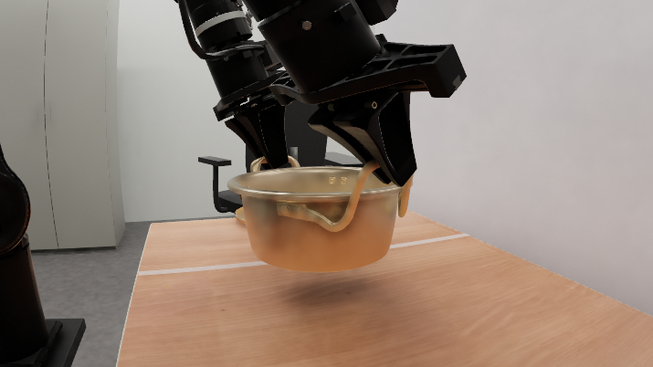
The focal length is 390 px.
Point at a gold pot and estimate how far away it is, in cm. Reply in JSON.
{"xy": [279, 221], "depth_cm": 29.4}
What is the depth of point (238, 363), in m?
0.249
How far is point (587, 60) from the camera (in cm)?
31.7
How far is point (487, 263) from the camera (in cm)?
42.3
